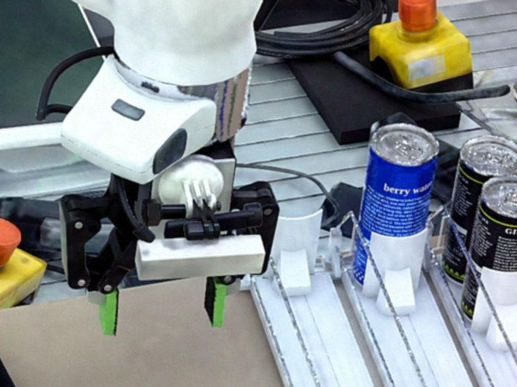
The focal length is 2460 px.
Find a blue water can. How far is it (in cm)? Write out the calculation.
Pixel: (408, 180)
Edge pixels: (390, 236), (407, 123)
Apparent size = √((407 − 390)² + (236 − 123)²) = 114 px
True size ≈ 8.8 cm
Distance from the camera = focal length × true size / apparent size = 2460 × 8.8 / 114 = 189.9 cm
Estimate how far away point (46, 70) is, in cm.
232.7
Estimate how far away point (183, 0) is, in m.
1.443
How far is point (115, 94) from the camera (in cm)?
149.8
